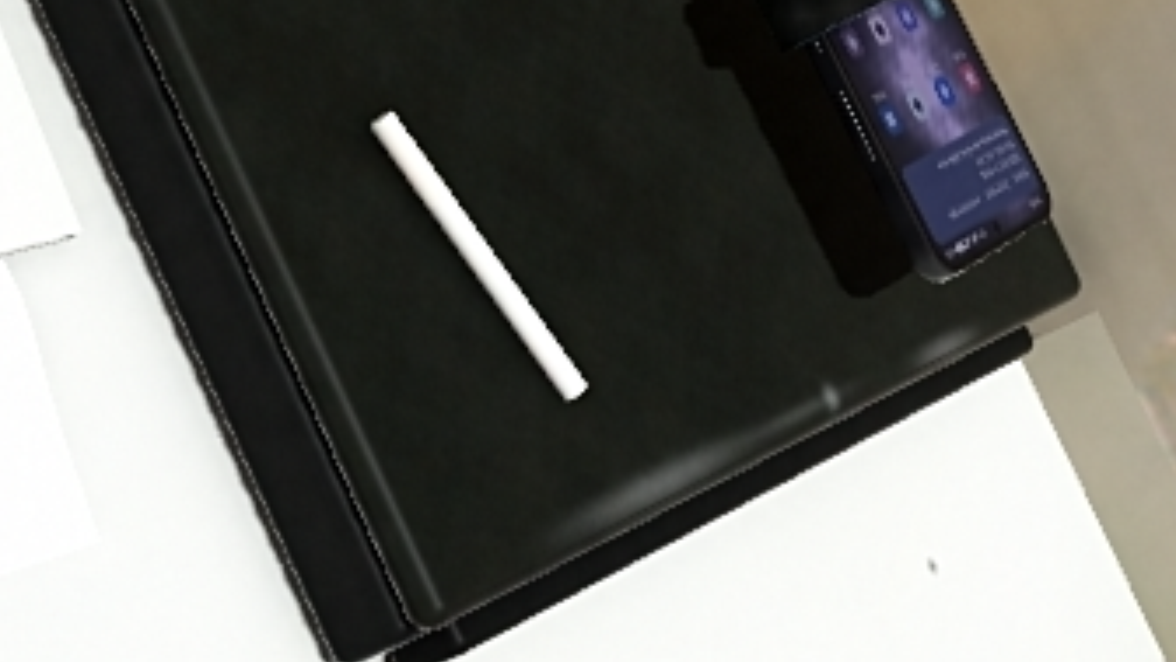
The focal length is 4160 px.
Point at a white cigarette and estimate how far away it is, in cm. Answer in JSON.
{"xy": [505, 295], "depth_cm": 106.2}
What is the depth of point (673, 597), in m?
1.141
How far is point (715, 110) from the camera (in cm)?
118.5
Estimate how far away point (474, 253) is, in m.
1.060
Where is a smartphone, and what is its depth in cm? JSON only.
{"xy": [943, 85], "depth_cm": 119.9}
